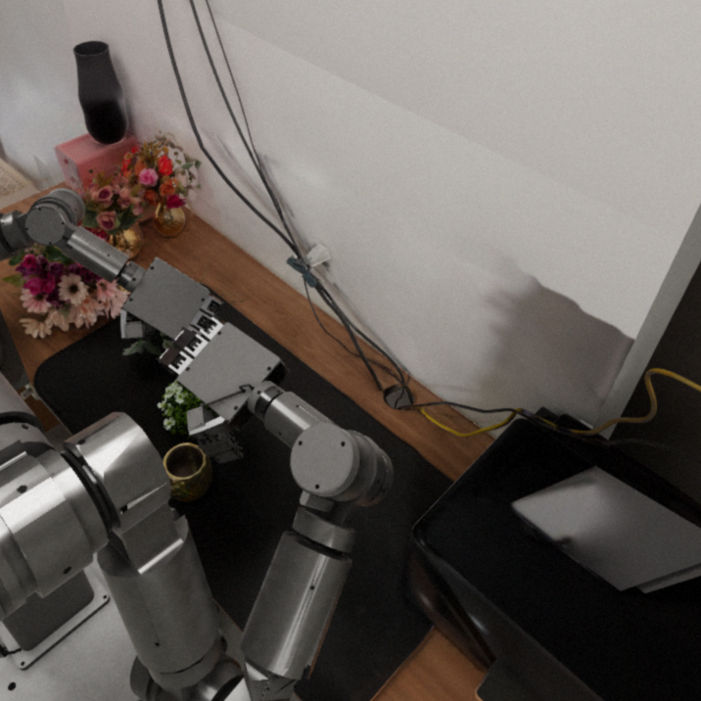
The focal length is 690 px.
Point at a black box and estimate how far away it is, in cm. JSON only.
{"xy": [528, 556], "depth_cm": 83.5}
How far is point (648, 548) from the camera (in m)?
0.80
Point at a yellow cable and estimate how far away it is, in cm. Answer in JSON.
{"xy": [654, 403], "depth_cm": 87.9}
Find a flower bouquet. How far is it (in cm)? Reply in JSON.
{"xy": [113, 208], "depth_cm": 134.4}
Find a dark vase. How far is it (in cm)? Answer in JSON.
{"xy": [103, 119], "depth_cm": 154.2}
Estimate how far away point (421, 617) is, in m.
0.93
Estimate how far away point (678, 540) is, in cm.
78.9
